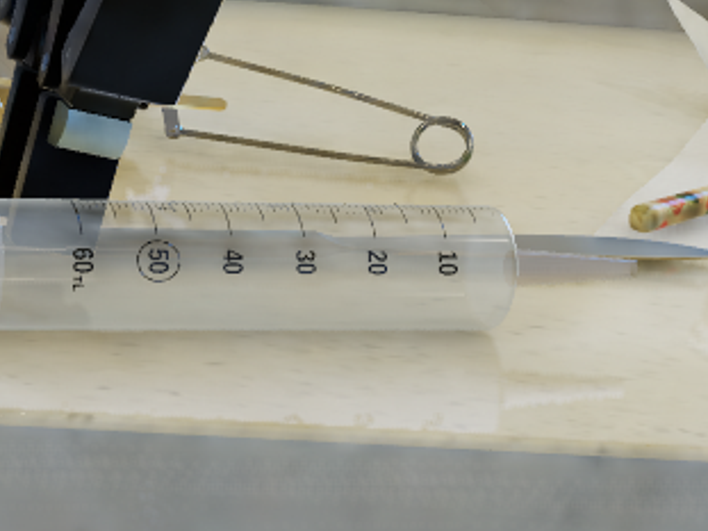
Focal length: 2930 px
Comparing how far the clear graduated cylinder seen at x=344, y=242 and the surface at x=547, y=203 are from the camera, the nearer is the clear graduated cylinder seen at x=344, y=242.
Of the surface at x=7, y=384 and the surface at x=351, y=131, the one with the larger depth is the surface at x=351, y=131.
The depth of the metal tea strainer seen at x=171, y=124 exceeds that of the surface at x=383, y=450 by twenty-eight centimetres.
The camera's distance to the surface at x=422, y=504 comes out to sixty-two centimetres.
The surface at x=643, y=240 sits eighty centimetres from the camera.
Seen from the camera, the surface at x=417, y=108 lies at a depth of one hundred centimetres.
